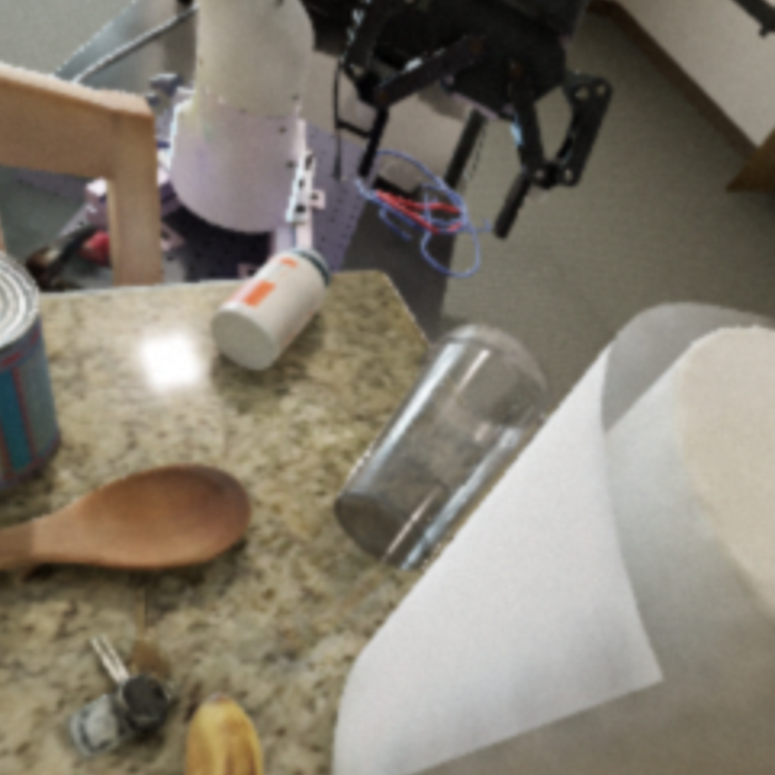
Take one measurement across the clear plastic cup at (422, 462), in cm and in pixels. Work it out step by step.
Real size ≈ 17.4 cm
Edge pixels: (355, 542), (522, 344)
Size in the image = √((522 − 355)² + (542 − 344)²) = 259 px
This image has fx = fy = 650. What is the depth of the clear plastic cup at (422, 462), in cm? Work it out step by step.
Depth = focal length × real size / size in the image = 650 × 17.4 / 259 = 43.7 cm
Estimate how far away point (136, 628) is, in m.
0.35
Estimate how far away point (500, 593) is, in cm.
18.9
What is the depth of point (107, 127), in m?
0.47
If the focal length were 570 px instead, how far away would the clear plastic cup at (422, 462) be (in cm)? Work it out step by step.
Depth = focal length × real size / size in the image = 570 × 17.4 / 259 = 38.3 cm
